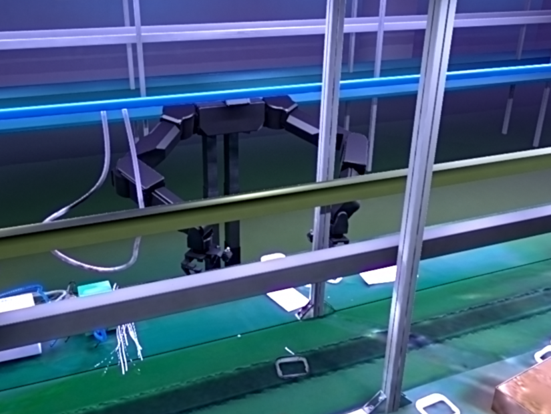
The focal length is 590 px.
* **more distant: the point at (360, 282) or the point at (370, 81):** the point at (360, 282)
* **spatial distance the point at (149, 103) to the upright post at (336, 11):** 0.5m
* **the upright post at (336, 11) z distance from camera:** 1.5m
* **estimated depth of the point at (135, 269):** 3.6m
* **camera-to-point at (149, 103) distance:** 1.4m
